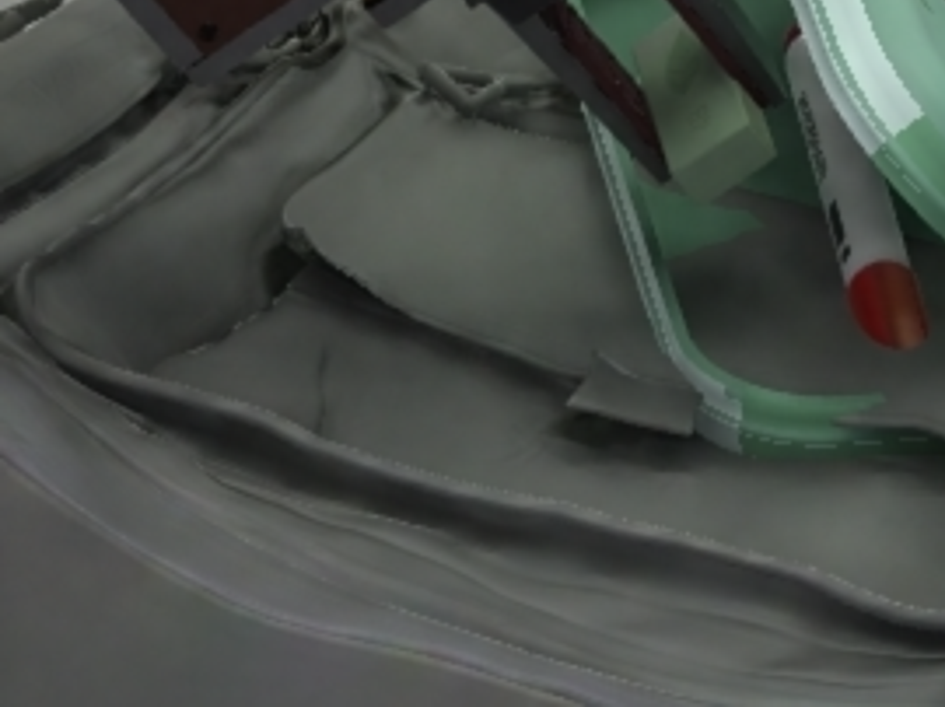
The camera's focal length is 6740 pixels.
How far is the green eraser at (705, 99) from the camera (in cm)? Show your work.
Real span: about 2.0 cm
Endpoints: (658, 133), (733, 80)
Apparent span = sqrt((733 - 658)^2 + (133 - 80)^2) = 92 px
Distance from the camera = focal length * real span / apparent span = 6740 * 2.0 / 92 = 146.5 cm
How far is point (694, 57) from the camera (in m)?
1.448
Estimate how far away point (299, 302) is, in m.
1.453
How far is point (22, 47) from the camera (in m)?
1.490
